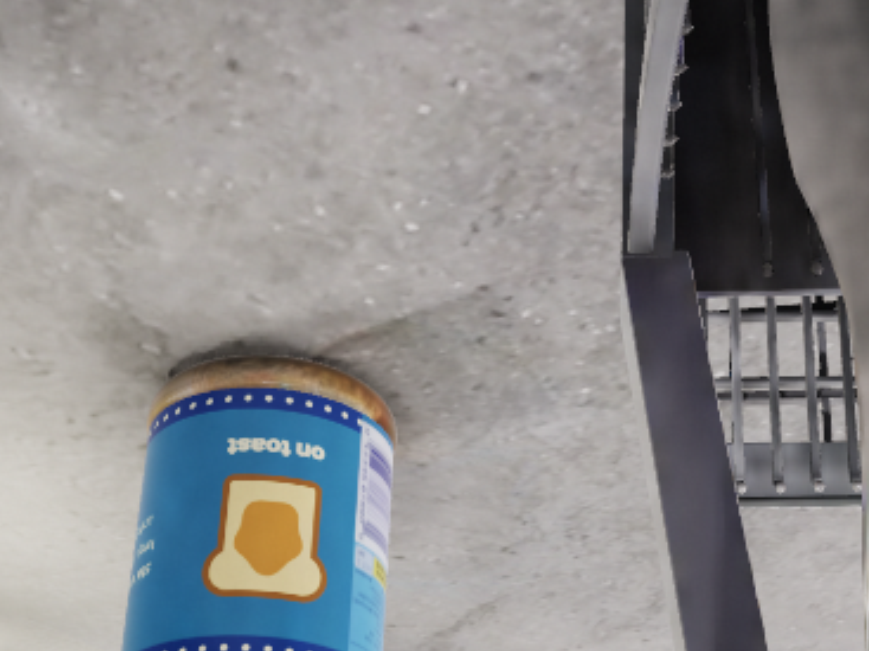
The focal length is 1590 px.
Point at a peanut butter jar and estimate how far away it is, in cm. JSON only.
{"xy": [247, 453], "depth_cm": 44.4}
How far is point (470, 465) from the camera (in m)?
0.533
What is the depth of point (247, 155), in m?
0.386
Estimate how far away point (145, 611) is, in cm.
43.1
